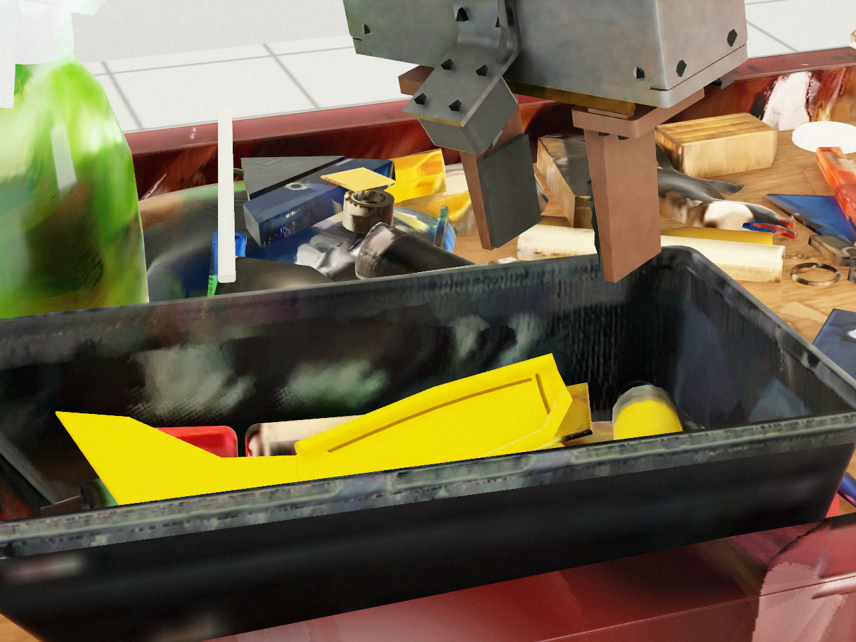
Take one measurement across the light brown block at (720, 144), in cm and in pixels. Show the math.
True span ~ 6.3 cm
Endpoints: (664, 154), (776, 136)
Span in pixels = sqrt((776 - 664)**2 + (154 - 136)**2) = 113 px
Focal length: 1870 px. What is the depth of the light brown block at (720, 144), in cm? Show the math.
Distance from the camera = focal length * true span / span in pixels = 1870 * 6.3 / 113 = 104.3 cm
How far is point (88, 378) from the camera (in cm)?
69.3
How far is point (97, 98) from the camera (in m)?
0.744
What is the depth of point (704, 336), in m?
0.732
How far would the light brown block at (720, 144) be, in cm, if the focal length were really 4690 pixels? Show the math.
Distance from the camera = focal length * true span / span in pixels = 4690 * 6.3 / 113 = 261.5 cm
